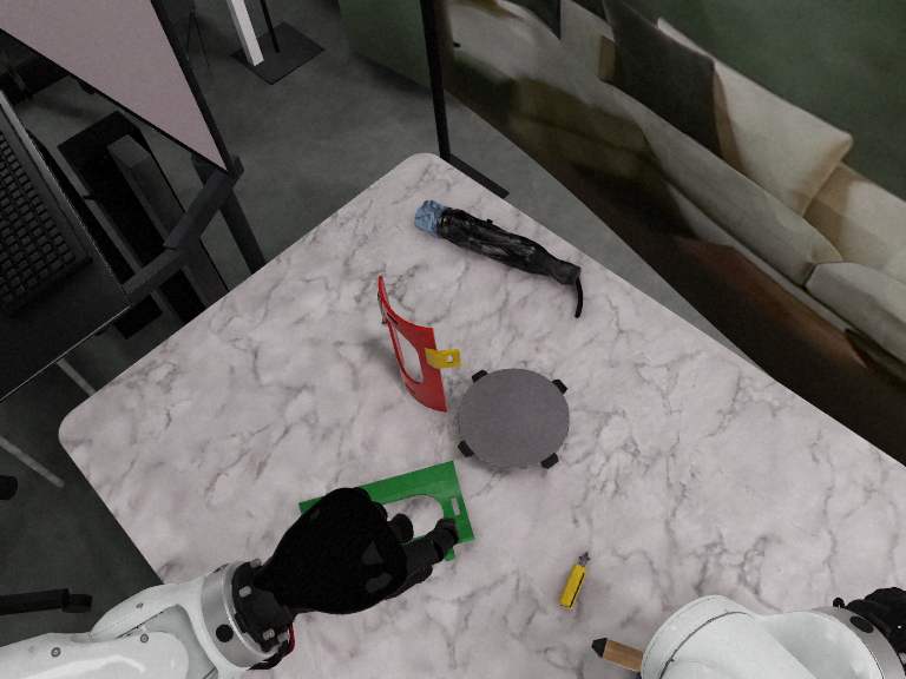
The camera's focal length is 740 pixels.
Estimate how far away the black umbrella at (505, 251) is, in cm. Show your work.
Actual size ≈ 26.6 cm
Endpoints: (422, 205), (582, 294)
Size in the image = √((582 − 422)² + (294 − 205)²) = 183 px
Distance = focal length × actual size ÷ size in the image = 740 × 26.6 ÷ 183 = 107.6 cm
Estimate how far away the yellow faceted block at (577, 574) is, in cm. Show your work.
Actual size ≈ 6.6 cm
Endpoints: (564, 606), (587, 551)
Size in the image = √((587 − 564)² + (606 − 551)²) = 60 px
Distance = focal length × actual size ÷ size in the image = 740 × 6.6 ÷ 60 = 81.4 cm
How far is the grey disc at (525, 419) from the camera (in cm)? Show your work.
Actual size ≈ 13.1 cm
Endpoints: (457, 419), (569, 419)
Size in the image = 569 − 457 = 112 px
Distance = focal length × actual size ÷ size in the image = 740 × 13.1 ÷ 112 = 86.6 cm
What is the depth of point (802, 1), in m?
0.850
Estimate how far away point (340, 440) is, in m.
0.927
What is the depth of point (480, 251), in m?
1.044
